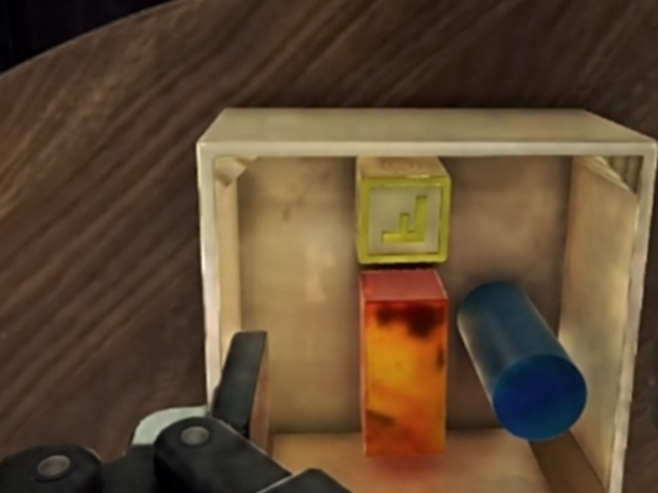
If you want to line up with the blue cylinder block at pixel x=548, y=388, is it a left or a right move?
Right
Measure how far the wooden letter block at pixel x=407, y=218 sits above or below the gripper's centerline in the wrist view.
Up: 8 mm
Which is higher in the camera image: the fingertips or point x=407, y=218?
Point x=407, y=218
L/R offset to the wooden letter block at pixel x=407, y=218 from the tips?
Left: 2 mm
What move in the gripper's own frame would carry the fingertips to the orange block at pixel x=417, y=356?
Right: 2 mm; down: 42 mm; forward: 76 mm
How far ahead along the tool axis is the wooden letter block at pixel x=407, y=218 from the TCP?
74 mm
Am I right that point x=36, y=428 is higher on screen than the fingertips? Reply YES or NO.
NO
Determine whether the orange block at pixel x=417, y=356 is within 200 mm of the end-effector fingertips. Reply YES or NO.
YES
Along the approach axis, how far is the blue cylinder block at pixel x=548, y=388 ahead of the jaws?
46 mm
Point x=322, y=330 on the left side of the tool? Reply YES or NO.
YES
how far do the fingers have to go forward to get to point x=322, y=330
105 mm
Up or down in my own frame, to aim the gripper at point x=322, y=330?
Down
